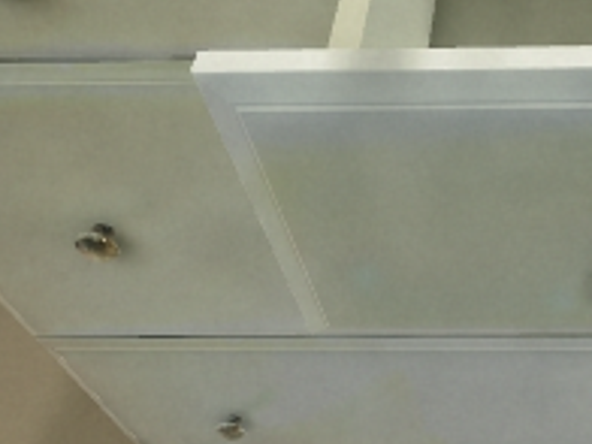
Q: Determine whether the lowest counter drawer at (466, 385) is located at a distance greater than 40 cm from the camera. (yes/no)
A: Yes.
Q: Work out how far the lowest counter drawer at (466, 385) is from point (240, 155). In centimeters, please. No need to be exact. Number only.
A: 55
Q: Tell me how far into the scene point (92, 194) sits, measured from the camera. In centimeters, please. No need to be exact. Number only.
A: 69
Q: How far away from the viewer does point (548, 134) sit, in centimeters? No need to be exact. Number only.
A: 28
Q: Please tell me the depth of point (240, 155) as seen from the camera. In centimeters, please. No need to be exact. Number only.
A: 33
Q: Which is further into the scene, point (209, 164) or point (267, 77)?
A: point (209, 164)
Q: Need depth of point (548, 19) from the camera. In centimeters, please. No need to be exact. Number only.
A: 47
Q: what's the real distance point (548, 134) to point (209, 164)
In centimeters, please. No need to be exact. Number only.
A: 39
